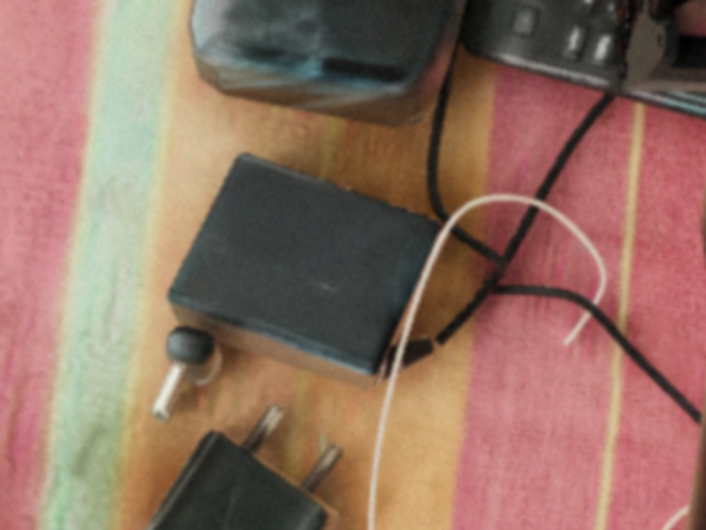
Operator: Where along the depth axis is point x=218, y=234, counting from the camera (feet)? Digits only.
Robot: 4.3
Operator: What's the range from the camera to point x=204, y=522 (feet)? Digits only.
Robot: 4.3
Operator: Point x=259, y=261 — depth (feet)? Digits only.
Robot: 4.3
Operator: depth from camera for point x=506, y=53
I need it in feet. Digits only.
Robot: 4.4
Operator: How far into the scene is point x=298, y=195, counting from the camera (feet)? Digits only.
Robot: 4.3
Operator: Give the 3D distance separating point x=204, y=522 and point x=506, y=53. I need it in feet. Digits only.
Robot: 0.5
